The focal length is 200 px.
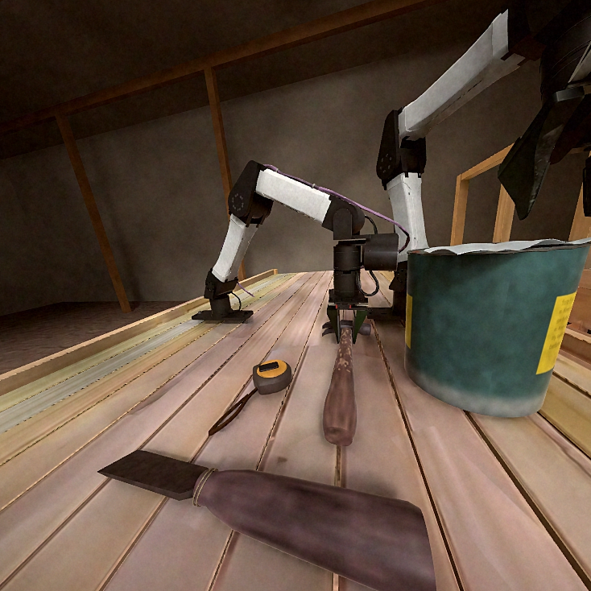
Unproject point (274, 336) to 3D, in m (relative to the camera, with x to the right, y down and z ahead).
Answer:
(-0.053, 0.112, 0.526)

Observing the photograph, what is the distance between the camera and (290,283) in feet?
4.220

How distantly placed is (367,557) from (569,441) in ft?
0.843

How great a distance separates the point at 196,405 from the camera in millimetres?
310

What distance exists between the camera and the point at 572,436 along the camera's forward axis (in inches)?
8.02

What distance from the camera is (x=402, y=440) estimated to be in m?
0.221

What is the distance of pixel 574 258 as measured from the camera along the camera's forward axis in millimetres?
186

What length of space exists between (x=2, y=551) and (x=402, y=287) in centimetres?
63.7

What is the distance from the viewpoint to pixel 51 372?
455 mm

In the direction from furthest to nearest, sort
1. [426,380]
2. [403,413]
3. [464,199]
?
[464,199]
[426,380]
[403,413]

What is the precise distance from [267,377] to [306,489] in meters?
0.173

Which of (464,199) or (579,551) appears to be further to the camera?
(464,199)

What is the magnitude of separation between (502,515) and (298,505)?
166 millimetres

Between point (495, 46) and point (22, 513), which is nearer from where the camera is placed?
point (22, 513)

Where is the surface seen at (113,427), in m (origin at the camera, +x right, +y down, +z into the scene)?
(-0.256, 0.188, 0.284)

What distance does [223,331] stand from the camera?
0.601 m

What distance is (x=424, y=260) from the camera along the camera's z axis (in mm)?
253

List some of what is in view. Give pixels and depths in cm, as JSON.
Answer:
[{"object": "chisel", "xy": [257, 508], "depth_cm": 14.7}]
